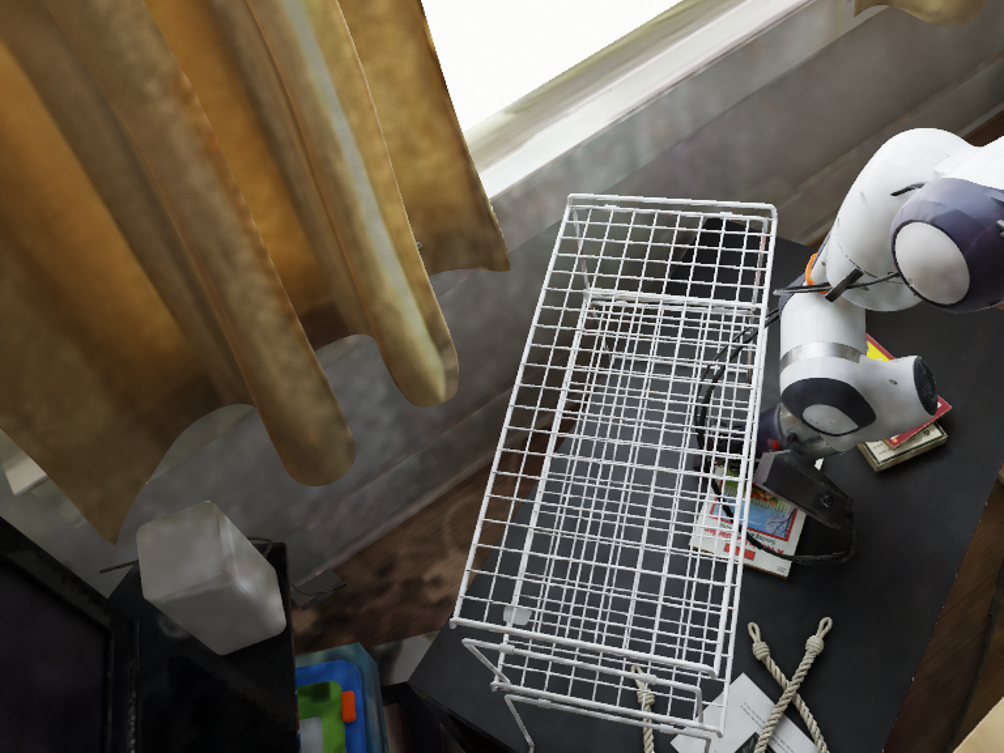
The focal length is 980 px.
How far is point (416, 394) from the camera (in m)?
1.187
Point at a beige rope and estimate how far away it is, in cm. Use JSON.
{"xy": [791, 688], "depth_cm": 118.7}
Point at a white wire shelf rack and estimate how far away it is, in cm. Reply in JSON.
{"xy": [630, 711], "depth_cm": 102.2}
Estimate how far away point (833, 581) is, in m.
1.273
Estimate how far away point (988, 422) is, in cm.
135.7
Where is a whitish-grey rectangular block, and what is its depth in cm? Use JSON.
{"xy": [188, 574], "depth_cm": 109.9}
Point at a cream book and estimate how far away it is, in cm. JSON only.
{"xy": [877, 455], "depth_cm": 133.6}
